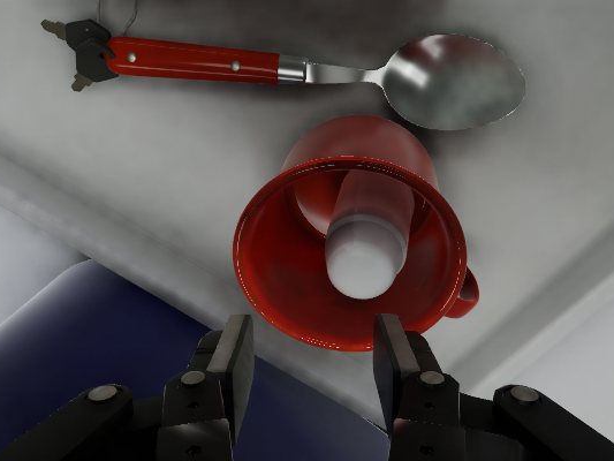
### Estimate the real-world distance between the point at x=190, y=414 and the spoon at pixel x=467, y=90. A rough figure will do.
Close to 0.18m.

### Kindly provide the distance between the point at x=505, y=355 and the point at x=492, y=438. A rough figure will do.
Looks like 0.20m.

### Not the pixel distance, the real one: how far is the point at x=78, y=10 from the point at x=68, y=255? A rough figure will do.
I get 0.15m.

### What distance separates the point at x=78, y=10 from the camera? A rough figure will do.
Depth: 0.24m.

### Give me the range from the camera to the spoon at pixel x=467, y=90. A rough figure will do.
0.22m from the camera.

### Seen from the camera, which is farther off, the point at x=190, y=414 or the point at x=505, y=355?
That's the point at x=505, y=355.

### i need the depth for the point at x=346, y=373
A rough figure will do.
It's 0.32m away.

